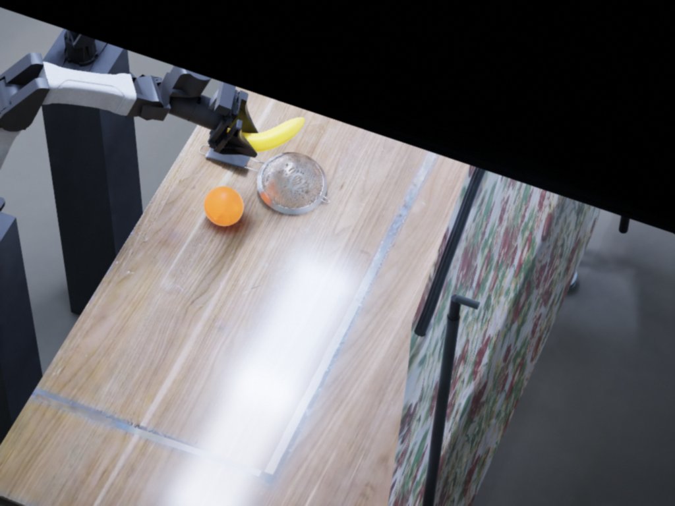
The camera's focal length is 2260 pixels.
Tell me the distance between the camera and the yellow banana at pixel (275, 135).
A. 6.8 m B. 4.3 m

B.

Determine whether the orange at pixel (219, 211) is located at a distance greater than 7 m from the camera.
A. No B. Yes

A.

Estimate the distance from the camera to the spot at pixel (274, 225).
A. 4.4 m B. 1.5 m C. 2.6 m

A.

